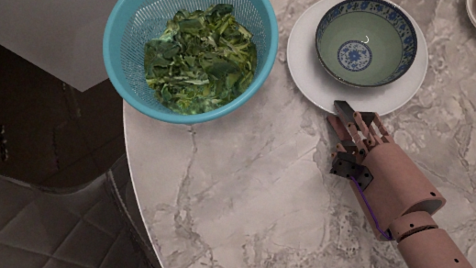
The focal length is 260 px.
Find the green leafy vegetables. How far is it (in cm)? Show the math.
Position in the image: (196, 52)
Edges: (144, 68), (256, 50)
Apparent size = sqrt((256 - 144)^2 + (68 - 50)^2) = 113 px
Actual size: about 20.1 cm
Distance = focal length * actual size / apparent size = 260 * 20.1 / 113 = 46.2 cm
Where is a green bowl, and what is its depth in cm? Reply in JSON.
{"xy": [354, 33], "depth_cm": 45.0}
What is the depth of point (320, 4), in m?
0.456
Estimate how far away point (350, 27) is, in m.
0.446
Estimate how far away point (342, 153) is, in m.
0.329
